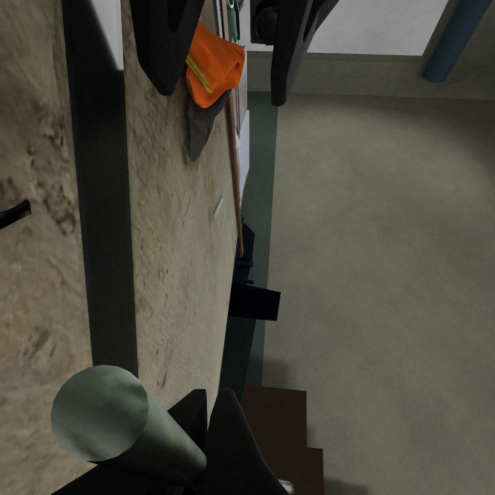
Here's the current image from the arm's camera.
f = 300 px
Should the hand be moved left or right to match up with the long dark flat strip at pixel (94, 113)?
left

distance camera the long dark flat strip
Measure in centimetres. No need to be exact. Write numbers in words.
twenty-one centimetres

